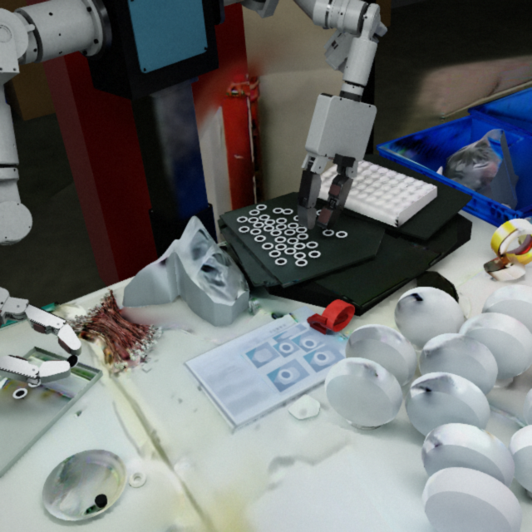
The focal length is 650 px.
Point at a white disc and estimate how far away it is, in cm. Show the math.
Location: (362, 391)
Edges: (335, 363), (391, 420)
Span in the image = sqrt((391 - 335)^2 + (420 - 363)^2) = 80 px
Physical span ≈ 13.1 cm
Depth = focal length * physical span / span in the image = 650 * 13.1 / 80 = 106.4 cm
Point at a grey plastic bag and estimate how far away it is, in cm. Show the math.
Location: (189, 269)
Edges: (158, 259), (225, 324)
Span in the image = sqrt((225 - 158)^2 + (324 - 259)^2) = 93 px
Physical span ≈ 20.8 cm
Depth = focal length * physical span / span in the image = 650 * 20.8 / 93 = 145.4 cm
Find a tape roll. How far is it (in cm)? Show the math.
Location: (510, 260)
Edges: (501, 280), (521, 218)
Span in the image = sqrt((521 - 501)^2 + (280 - 218)^2) = 65 px
Physical span ≈ 14.6 cm
Depth = focal length * physical span / span in the image = 650 * 14.6 / 65 = 146.0 cm
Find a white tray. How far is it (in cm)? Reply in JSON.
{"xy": [398, 189], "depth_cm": 158.6}
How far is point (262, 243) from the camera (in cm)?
153.8
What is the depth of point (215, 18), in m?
1.67
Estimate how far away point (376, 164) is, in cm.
175.3
